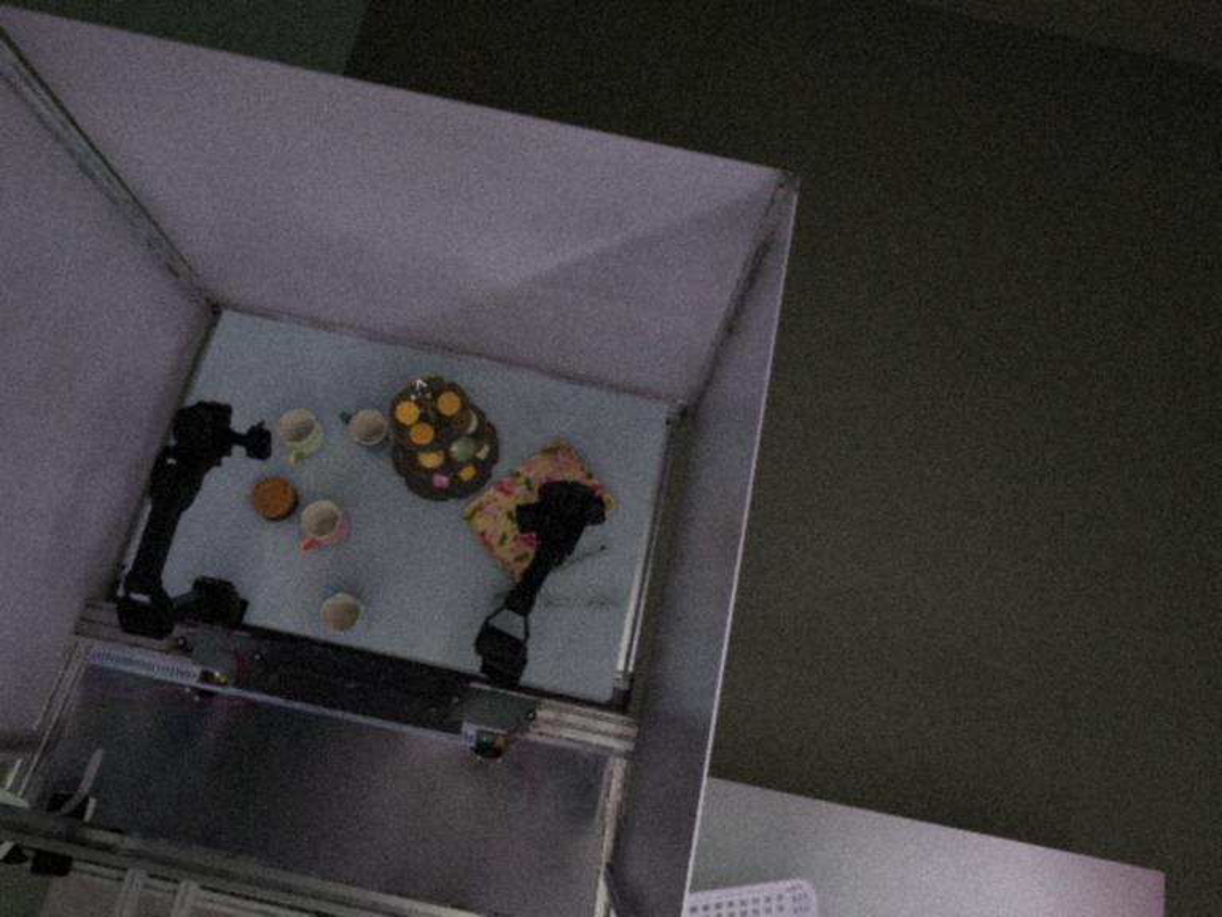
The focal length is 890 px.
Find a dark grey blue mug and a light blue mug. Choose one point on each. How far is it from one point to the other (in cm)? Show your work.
Dark grey blue mug: pixel (369, 421), depth ~ 204.3 cm
Light blue mug: pixel (352, 620), depth ~ 195.2 cm
Difference in the image plane ~ 44.0 cm
Depth difference = 204.3 - 195.2 = 9.1 cm
Total distance = sqrt(difference in the image plane**2 + depth difference**2) = sqrt(44.0**2 + 9.1**2) = 44.9 cm
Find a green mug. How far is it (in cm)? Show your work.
Pixel: (288, 427)
Opposite edges: (291, 409), (307, 453)
Apparent size = sqrt((307 - 291)**2 + (453 - 409)**2) = 47 px
Physical size ~ 10.5 cm
Depth = focal length * physical size / apparent size = 890 * 10.5 / 47 = 198.8 cm
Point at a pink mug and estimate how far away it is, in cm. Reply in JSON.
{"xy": [323, 524], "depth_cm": 201.3}
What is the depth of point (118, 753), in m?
1.852
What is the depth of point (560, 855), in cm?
184.7
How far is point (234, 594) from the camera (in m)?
1.838
